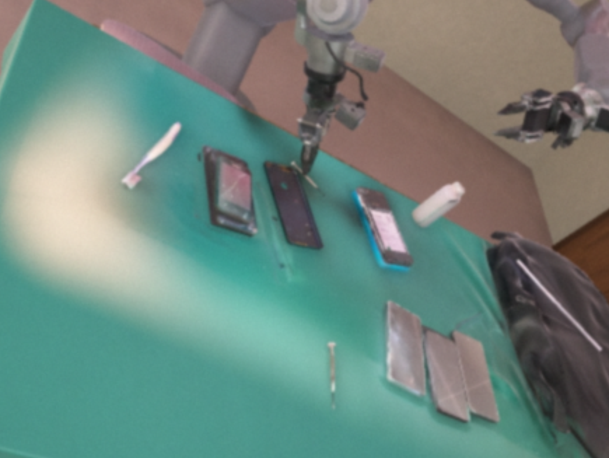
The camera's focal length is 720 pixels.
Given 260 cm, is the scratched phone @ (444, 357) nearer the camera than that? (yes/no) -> yes
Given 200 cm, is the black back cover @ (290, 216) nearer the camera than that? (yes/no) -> yes
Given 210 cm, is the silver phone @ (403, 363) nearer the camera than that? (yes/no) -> yes
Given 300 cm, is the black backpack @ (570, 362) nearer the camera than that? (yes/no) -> yes
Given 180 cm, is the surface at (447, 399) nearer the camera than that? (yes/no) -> yes
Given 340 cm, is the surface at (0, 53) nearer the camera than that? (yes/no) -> yes
